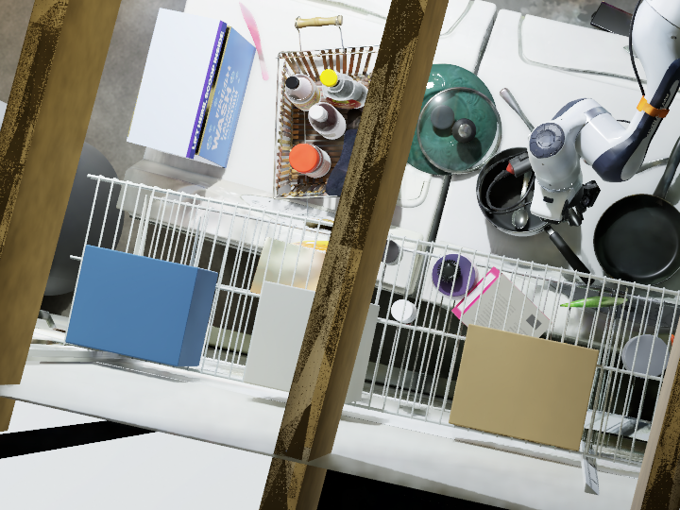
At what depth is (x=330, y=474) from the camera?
4.059m

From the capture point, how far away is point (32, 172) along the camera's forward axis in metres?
1.775

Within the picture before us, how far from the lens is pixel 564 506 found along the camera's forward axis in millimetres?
1763

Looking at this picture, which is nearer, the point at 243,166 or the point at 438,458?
the point at 438,458

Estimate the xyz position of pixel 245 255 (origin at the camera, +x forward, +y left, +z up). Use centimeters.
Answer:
(432.5, 27.2, -0.1)

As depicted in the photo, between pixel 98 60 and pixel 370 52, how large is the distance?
144.9cm

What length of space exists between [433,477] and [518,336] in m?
0.728

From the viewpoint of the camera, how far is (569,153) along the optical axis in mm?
2787

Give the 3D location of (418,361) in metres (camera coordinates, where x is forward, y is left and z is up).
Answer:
(4.229, -0.222, -0.299)

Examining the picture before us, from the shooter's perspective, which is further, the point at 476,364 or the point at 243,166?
the point at 243,166

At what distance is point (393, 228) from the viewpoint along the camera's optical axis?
10.908 feet

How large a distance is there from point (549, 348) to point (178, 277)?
2.067 ft

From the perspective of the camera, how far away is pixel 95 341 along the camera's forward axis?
100.37 inches

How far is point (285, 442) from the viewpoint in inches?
66.16

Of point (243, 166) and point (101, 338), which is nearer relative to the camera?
point (101, 338)

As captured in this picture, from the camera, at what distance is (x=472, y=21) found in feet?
11.124

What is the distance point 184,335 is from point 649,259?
3.882 feet
